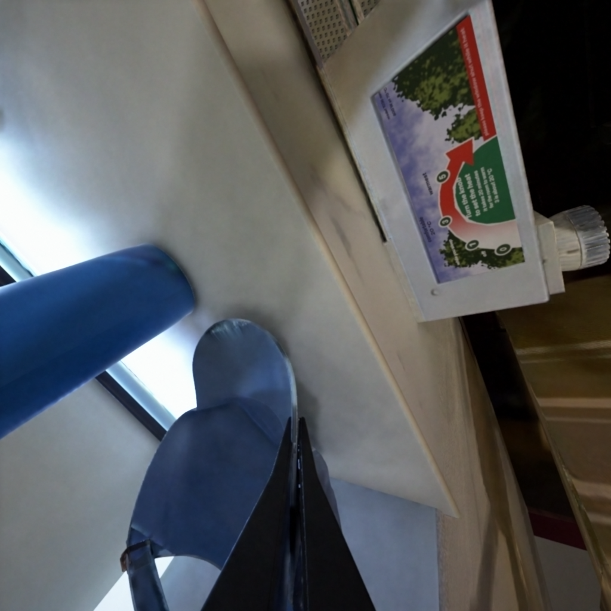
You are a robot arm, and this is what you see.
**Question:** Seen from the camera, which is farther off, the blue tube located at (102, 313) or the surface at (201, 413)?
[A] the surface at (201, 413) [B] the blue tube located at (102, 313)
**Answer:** [A]

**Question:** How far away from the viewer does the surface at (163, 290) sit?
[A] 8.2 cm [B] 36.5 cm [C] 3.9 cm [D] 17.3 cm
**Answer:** [D]

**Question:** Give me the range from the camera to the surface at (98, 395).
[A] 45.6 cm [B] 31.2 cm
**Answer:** [B]

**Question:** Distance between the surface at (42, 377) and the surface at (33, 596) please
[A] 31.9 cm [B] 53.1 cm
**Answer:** [A]

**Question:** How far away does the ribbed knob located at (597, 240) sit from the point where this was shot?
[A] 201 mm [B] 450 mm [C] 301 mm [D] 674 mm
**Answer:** [A]

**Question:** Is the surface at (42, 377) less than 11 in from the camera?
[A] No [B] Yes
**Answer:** [B]

